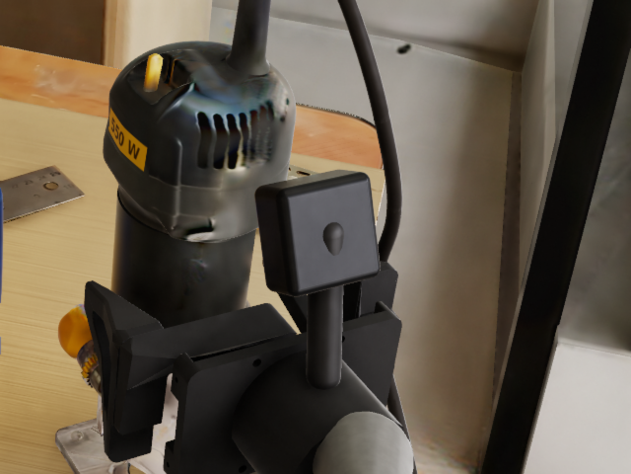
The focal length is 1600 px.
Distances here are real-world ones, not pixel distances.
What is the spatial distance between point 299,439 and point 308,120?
21.92 inches

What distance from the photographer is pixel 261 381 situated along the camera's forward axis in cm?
64.4

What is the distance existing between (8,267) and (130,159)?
290 mm

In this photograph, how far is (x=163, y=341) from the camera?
640 mm

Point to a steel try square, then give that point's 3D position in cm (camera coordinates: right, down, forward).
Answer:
[26,190], at (-18.1, -2.9, 100.1)

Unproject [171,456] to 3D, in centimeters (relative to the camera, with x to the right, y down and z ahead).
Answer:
(-5.9, 9.0, 65.7)

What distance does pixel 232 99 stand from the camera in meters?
0.661

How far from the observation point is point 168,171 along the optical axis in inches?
26.07

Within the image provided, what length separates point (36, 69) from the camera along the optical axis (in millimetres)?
1164

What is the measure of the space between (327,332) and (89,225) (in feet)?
1.282

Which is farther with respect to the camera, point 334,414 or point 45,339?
point 45,339

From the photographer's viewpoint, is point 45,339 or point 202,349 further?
point 45,339

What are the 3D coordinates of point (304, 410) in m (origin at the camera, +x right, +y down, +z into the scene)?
(-0.004, 0.068, 0.628)

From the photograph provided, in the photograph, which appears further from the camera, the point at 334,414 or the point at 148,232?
the point at 148,232

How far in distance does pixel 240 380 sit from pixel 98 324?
9.0 cm

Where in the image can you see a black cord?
(392, 221)

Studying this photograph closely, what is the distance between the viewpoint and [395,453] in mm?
600

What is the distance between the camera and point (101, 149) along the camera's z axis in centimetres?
105.6

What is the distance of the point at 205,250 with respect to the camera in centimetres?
69.2
